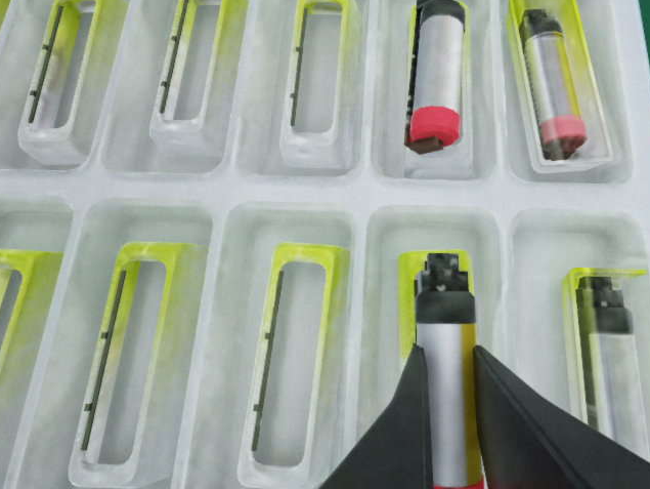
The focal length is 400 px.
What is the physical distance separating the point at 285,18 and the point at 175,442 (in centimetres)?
17.3

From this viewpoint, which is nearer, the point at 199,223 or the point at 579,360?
the point at 579,360

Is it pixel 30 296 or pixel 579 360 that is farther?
pixel 30 296

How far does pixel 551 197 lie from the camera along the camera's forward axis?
0.423ft

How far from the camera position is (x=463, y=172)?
0.146m

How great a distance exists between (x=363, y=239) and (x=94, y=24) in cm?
14.5

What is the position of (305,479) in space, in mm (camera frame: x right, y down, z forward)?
(-4, 68, 132)

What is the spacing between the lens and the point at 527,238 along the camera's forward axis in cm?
14.5

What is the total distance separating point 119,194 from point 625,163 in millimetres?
184

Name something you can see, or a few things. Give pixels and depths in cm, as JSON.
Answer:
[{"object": "battery case", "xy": [534, 16], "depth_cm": 14.7}, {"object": "empty case", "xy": [179, 304], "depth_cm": 15.3}]

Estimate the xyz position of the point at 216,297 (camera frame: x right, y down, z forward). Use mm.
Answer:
(-34, 17, 147)

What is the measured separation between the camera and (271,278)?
145 mm

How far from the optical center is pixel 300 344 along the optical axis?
0.510ft

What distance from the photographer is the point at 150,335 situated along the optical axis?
16.7 cm

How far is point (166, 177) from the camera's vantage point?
0.157 m

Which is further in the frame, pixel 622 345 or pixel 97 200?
pixel 97 200

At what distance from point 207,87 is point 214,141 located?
0.021 metres

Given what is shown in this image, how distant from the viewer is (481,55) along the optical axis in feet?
0.499
